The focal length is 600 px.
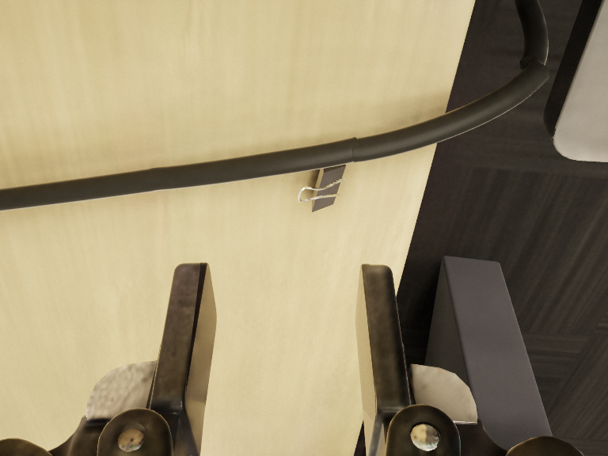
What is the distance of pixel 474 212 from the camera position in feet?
4.223

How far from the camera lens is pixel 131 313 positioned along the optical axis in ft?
0.927

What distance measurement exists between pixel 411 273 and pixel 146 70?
1267mm

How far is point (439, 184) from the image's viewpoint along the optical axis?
4.066ft

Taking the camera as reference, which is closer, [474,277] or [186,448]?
[186,448]

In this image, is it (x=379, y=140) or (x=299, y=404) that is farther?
(x=299, y=404)

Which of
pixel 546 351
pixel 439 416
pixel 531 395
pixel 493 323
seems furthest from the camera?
pixel 546 351

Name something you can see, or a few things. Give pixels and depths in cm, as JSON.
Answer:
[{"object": "black cable", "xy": [409, 138], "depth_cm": 19.4}, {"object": "binder clip", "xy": [327, 188], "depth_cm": 22.0}]

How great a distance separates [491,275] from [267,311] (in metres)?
1.157

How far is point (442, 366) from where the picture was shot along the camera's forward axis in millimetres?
1394

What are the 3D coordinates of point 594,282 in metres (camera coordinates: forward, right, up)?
(1.423, 0.690, -0.129)

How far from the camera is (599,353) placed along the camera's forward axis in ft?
5.271

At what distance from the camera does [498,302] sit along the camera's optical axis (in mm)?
1288

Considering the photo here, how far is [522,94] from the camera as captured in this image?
19.5cm

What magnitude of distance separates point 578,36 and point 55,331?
0.294 metres

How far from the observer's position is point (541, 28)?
0.693ft

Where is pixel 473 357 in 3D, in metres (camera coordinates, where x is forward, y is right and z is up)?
(1.169, 0.331, -0.252)

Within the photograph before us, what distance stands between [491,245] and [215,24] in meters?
1.252
